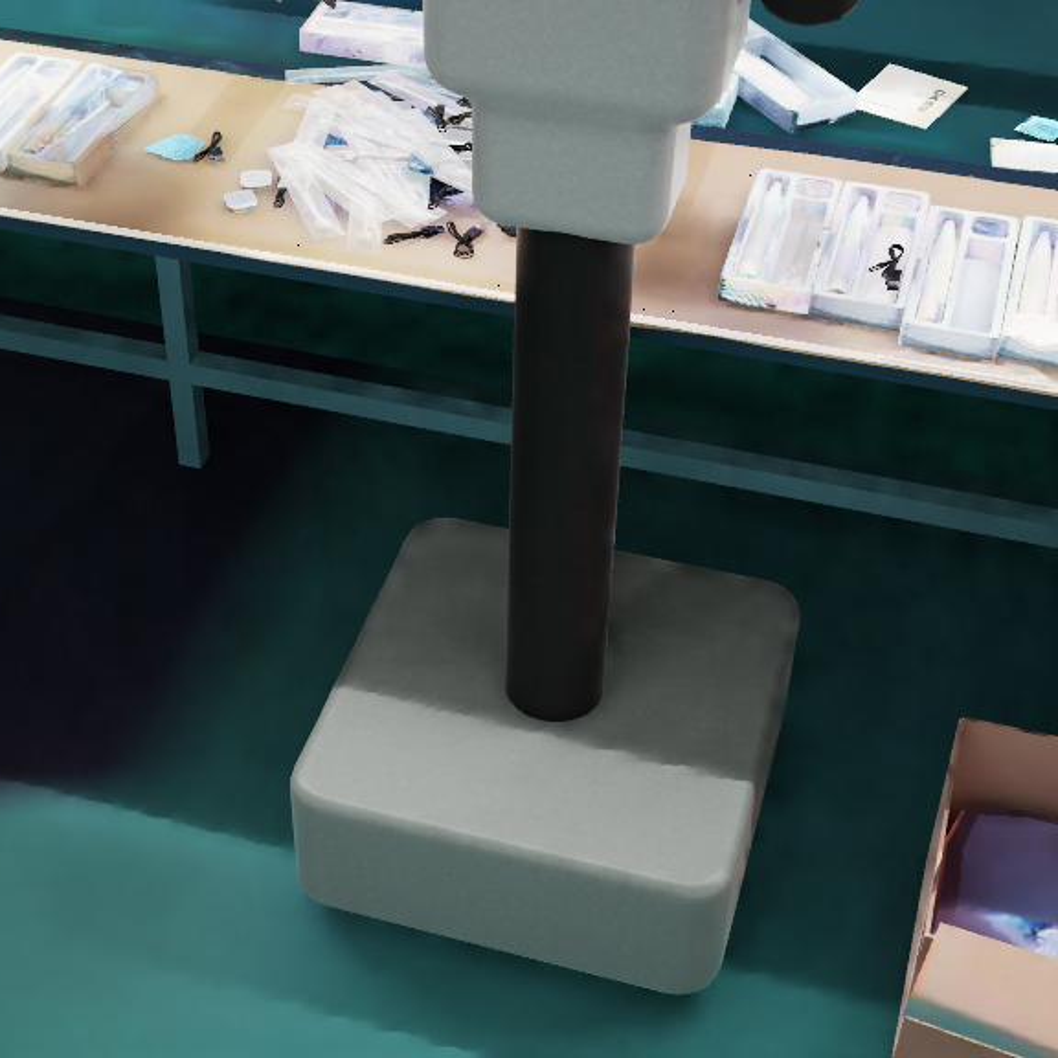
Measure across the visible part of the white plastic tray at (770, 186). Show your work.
True size ≈ 10.7 cm
Edge pixels: (738, 227), (822, 251)
Size in the image = sqrt((822 - 738)^2 + (251 - 227)^2) = 87 px
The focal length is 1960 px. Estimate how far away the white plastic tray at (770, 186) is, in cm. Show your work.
Distance from the camera = focal length * true size / size in the image = 1960 * 10.7 / 87 = 241.1 cm
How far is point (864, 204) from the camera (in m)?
2.436
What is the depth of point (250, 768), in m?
2.842
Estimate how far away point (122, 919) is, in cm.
264.5
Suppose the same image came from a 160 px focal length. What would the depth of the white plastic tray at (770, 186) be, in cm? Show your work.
Distance from the camera = focal length * true size / size in the image = 160 * 10.7 / 87 = 19.7 cm
